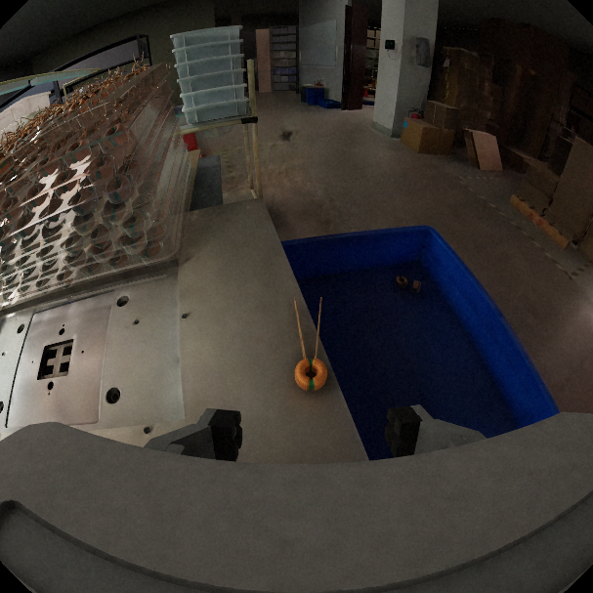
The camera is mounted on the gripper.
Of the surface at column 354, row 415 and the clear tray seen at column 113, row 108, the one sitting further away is the surface at column 354, row 415.
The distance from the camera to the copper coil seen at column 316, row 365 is 17cm.
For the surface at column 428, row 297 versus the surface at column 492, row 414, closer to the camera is the surface at column 492, row 414.
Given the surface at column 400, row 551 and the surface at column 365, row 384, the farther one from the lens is the surface at column 365, row 384.
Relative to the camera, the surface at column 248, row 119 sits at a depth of 105cm.
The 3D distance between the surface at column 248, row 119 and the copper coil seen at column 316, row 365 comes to 123cm.
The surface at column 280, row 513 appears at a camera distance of 4cm.
